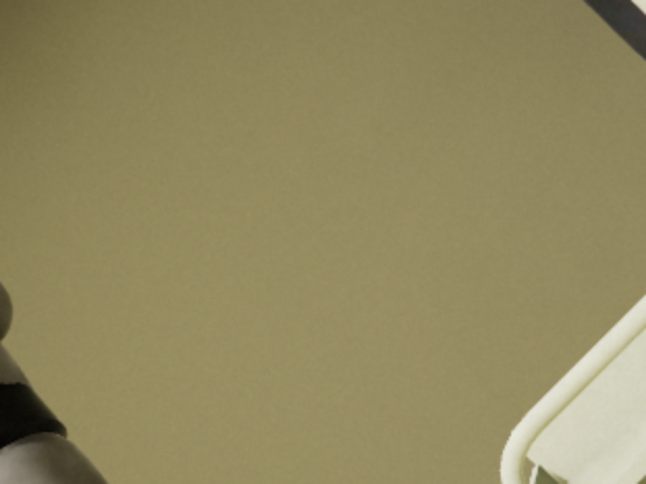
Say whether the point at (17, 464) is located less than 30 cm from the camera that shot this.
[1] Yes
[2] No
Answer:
2
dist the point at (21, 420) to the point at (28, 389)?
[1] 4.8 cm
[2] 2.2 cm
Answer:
2
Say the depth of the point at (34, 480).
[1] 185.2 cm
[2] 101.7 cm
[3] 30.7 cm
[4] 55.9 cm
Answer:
4
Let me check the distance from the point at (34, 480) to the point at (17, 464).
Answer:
0.9 cm
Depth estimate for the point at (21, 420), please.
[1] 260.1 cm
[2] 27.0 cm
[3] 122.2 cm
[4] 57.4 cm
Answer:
4
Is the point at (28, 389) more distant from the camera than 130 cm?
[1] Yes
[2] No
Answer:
2
